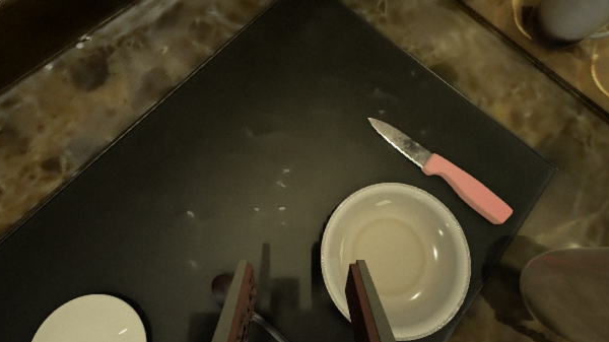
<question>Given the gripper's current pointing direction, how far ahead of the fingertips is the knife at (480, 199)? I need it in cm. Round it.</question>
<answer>~14 centimeters</answer>
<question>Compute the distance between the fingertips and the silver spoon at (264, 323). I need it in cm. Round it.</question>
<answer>~14 centimeters</answer>
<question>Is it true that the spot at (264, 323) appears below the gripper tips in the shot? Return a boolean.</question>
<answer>true</answer>
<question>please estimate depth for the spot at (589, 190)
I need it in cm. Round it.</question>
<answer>~27 centimeters</answer>
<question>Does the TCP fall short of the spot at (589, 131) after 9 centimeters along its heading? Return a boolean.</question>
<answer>true</answer>
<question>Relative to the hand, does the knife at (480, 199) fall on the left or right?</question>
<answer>right</answer>
